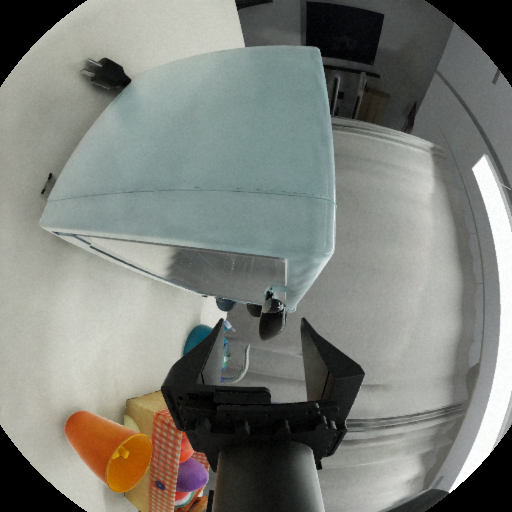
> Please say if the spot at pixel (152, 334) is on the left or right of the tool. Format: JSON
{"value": "left"}
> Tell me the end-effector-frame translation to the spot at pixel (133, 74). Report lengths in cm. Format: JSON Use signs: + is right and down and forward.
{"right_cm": -14.9, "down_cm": -27.0, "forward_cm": 3.2}
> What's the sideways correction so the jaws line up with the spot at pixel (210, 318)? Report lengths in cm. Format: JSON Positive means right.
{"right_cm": -12.6}
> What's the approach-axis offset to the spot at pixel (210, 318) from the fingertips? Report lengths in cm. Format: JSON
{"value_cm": 32.5}
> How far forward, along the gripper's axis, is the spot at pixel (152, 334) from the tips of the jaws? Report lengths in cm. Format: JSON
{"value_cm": 9.1}
